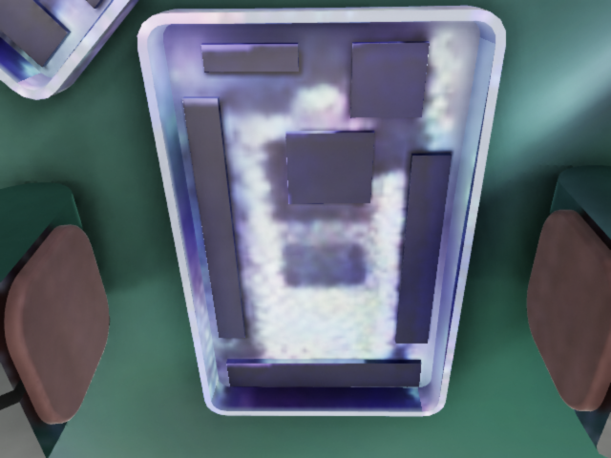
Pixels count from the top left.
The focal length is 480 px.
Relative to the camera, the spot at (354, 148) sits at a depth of 4 in.
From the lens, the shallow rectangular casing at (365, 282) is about 5 in away.
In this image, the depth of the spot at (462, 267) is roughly 4 in.
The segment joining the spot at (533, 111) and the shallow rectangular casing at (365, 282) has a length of 2 in.
